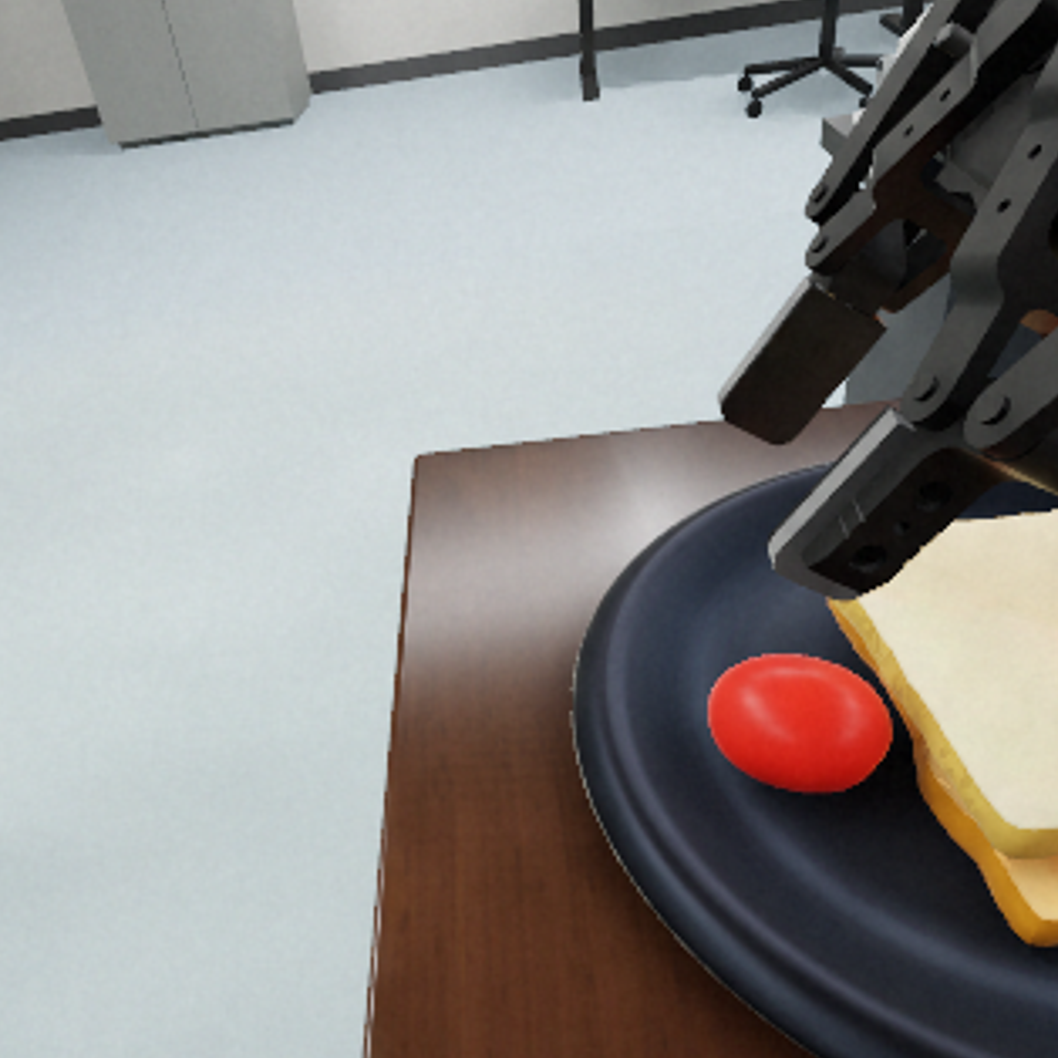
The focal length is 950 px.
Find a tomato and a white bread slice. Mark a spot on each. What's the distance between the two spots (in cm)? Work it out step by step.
Tomato: at (763, 722), depth ≈ 25.3 cm
White bread slice: at (1025, 625), depth ≈ 26.3 cm
Offset in the image plane ≈ 8.1 cm
Depth offset = 26.3 - 25.3 = 1.0 cm
Straight-line distance = √(offset in the image plane² + depth offset²) = √(8.1² + 1.0²) = 8.2 cm
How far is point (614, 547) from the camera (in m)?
0.38
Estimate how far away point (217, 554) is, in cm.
175.6
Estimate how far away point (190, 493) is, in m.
1.94
